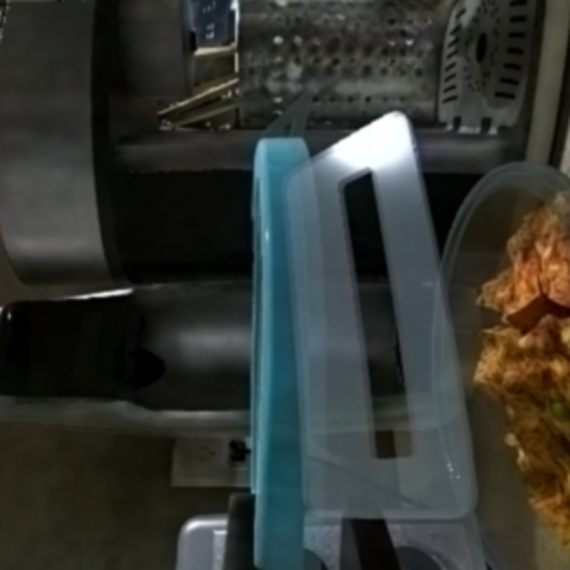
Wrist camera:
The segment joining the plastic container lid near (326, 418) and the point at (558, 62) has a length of 27.2 cm.
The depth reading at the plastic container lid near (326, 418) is 8.3 cm.
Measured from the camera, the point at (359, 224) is 30.7 cm away.
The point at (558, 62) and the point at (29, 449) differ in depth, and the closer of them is the point at (558, 62).
